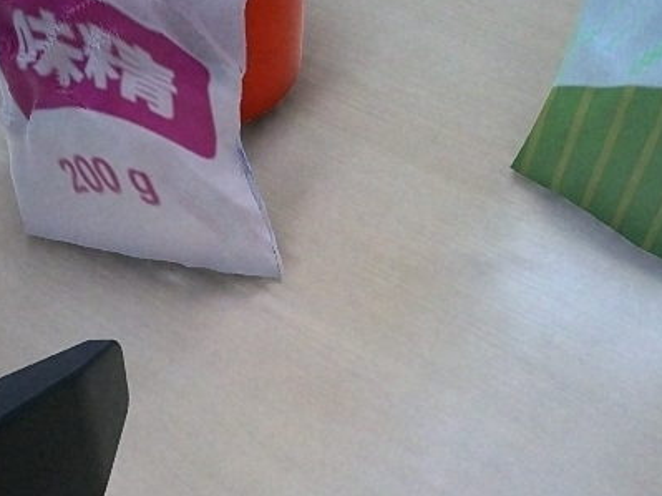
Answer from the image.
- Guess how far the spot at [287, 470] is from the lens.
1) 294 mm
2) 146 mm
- 1)
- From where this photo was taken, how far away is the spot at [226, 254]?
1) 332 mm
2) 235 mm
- 1)
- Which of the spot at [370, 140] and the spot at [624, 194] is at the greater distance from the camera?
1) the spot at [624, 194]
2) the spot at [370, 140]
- 2)
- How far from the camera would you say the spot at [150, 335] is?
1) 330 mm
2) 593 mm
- 1)
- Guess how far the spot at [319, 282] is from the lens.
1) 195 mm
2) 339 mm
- 2)
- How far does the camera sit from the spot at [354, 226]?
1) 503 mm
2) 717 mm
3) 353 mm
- 3)
